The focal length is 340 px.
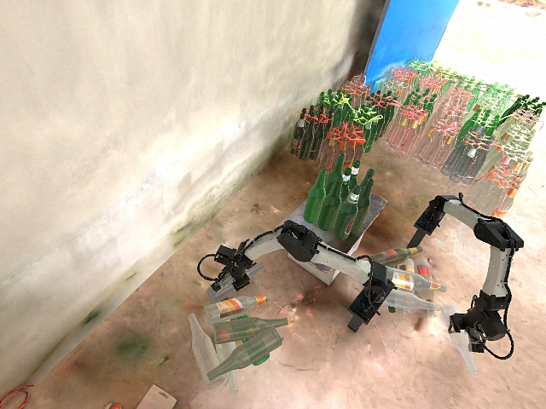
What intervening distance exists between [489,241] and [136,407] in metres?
1.30

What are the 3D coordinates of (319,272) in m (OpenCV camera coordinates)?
(0.206, 0.300, 1.485)

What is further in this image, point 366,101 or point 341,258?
point 366,101

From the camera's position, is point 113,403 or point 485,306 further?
point 485,306

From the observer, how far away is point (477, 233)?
1.20 m

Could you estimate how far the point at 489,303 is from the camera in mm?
1166

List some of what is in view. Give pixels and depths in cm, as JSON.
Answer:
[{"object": "clear bottle", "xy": [234, 308], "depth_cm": 124.4}, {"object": "green bottle", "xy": [326, 210], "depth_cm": 133.9}]

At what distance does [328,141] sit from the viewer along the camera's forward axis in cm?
188.9

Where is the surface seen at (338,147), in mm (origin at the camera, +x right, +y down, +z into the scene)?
(367, -319, 1889)

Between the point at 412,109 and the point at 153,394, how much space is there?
212.3cm

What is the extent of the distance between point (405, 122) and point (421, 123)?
0.13 metres

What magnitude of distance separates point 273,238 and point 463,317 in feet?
2.71

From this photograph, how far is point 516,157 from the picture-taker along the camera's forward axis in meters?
1.93

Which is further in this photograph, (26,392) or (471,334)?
(471,334)

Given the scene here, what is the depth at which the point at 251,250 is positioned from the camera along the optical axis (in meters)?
1.18

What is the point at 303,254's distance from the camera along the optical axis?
1081mm

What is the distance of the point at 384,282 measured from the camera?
107.9 centimetres

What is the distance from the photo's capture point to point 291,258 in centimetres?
157.6
